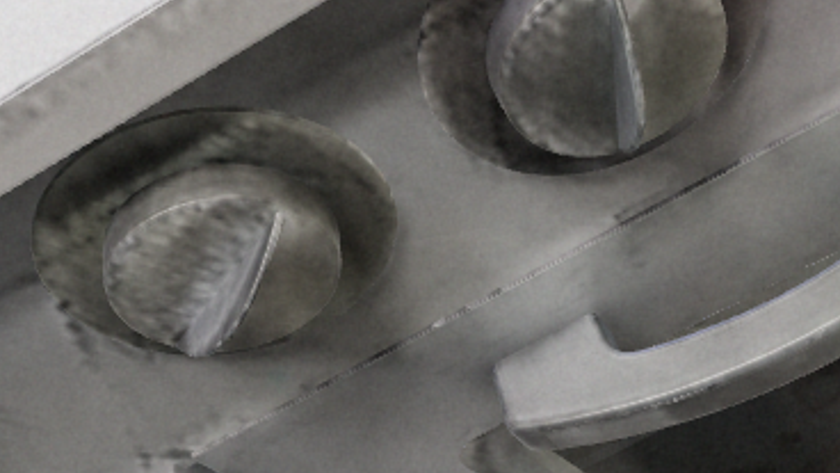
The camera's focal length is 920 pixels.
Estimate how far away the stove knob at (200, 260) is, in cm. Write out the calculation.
True size ≈ 3.7 cm
Endpoints: (103, 260), (340, 260)
Size in pixels = 340 - 103 = 237 px
Depth = focal length × true size / size in pixels = 920 × 3.7 / 237 = 14.4 cm
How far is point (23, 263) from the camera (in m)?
0.15
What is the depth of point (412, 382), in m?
0.20
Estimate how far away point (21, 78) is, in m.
0.12
